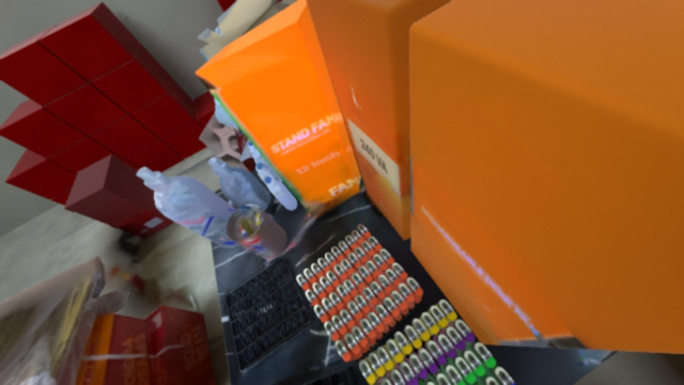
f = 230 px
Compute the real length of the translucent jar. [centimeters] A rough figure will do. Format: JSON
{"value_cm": 11}

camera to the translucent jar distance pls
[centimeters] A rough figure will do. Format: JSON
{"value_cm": 38}

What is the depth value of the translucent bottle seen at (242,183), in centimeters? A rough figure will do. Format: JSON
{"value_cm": 42}

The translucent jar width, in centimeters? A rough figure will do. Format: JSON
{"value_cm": 6}

